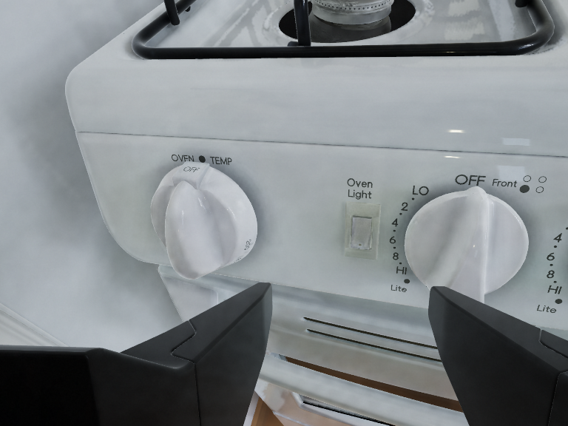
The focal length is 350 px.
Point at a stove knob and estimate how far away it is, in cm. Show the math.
Position in the image: (490, 245)
Edges: (424, 284), (505, 203)
Span in the image = √((505 − 424)² + (284 − 203)²) = 115 px
True span ≈ 5.0 cm
Distance from the camera = focal length × true span / span in the image = 350 × 5.0 / 115 = 15.2 cm
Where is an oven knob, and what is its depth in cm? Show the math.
Position in the image: (217, 231)
Edges: (179, 166), (226, 266)
Span in the image = √((226 − 179)² + (266 − 166)²) = 110 px
True span ≈ 5.7 cm
Distance from the camera = focal length × true span / span in the image = 350 × 5.7 / 110 = 18.1 cm
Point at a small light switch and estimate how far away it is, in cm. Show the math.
Position in the image: (359, 224)
Edges: (360, 249), (362, 216)
Span in the image = √((362 − 360)² + (249 − 216)²) = 33 px
True span ≈ 1.7 cm
Distance from the camera = focal length × true span / span in the image = 350 × 1.7 / 33 = 18.0 cm
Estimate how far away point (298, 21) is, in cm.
16.8
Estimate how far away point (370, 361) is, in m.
0.28
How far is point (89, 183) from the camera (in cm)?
32.5
